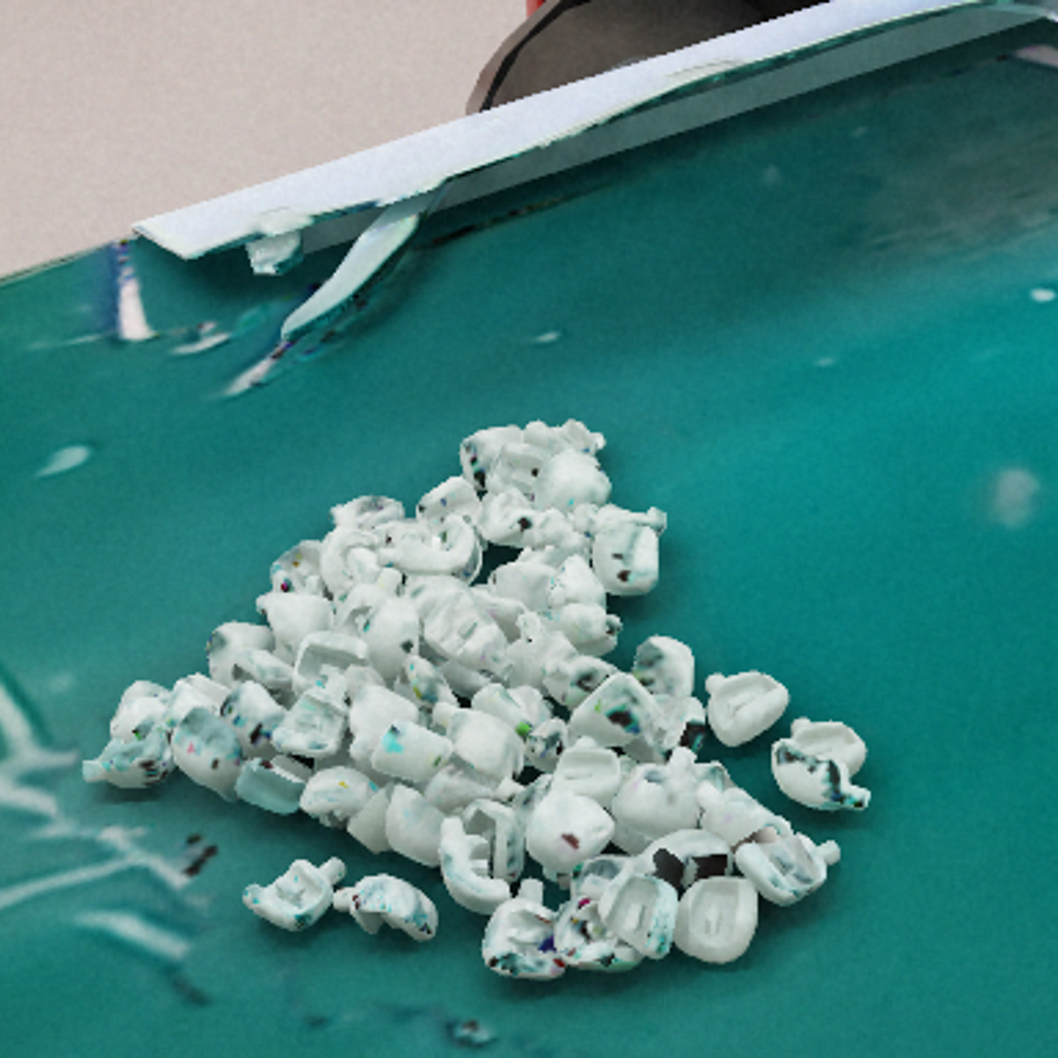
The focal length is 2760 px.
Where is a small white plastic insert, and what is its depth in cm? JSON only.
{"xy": [725, 916], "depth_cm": 39.0}
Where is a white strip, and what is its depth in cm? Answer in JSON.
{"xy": [772, 59], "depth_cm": 53.7}
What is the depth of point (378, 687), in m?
0.423
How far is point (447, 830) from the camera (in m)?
0.405
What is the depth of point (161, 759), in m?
0.439
